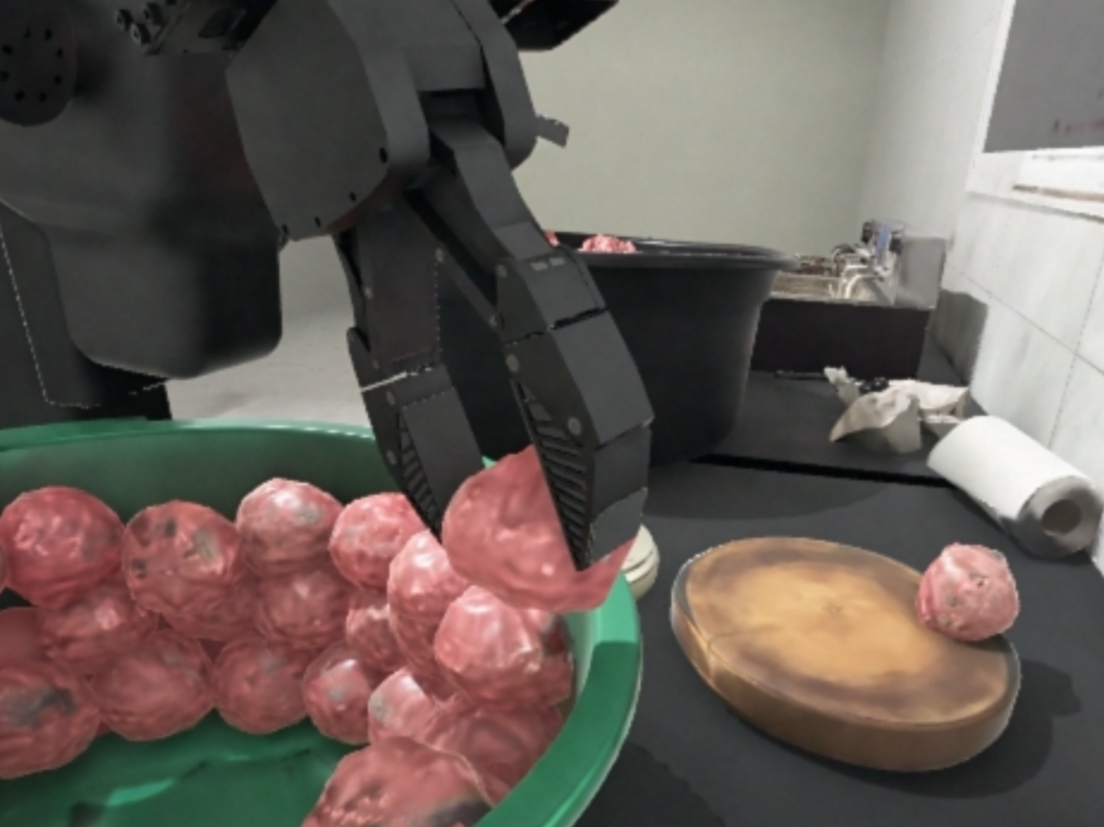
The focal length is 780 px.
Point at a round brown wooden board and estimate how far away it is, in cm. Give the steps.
Position in the image: (832, 677)
Edge pixels: (672, 594), (1012, 708)
Span in pixels = sqrt((1012 - 672)**2 + (708 - 594)**2) = 359 px
Physical span ~ 23.7 cm
Depth = focal length * physical span / span in pixels = 780 * 23.7 / 359 = 51.5 cm
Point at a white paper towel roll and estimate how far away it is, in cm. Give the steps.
Position in the image: (1016, 486)
Edge pixels: (991, 517), (1048, 451)
Span in pixels = sqrt((1048 - 991)**2 + (517 - 451)**2) = 87 px
Physical span ~ 8.5 cm
Depth = focal length * physical span / span in pixels = 780 * 8.5 / 87 = 76.2 cm
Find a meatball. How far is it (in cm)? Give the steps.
Position in the image: (486, 553)
Edge pixels: (463, 483), (601, 602)
Span in pixels = sqrt((601 - 463)**2 + (602 - 483)**2) = 182 px
Physical span ~ 6.3 cm
Depth = focal length * physical span / span in pixels = 780 * 6.3 / 182 = 27.0 cm
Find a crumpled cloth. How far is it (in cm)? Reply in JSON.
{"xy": [937, 405], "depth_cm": 110.1}
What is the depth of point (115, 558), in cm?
44.4
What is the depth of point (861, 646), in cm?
53.6
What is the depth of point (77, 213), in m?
0.702
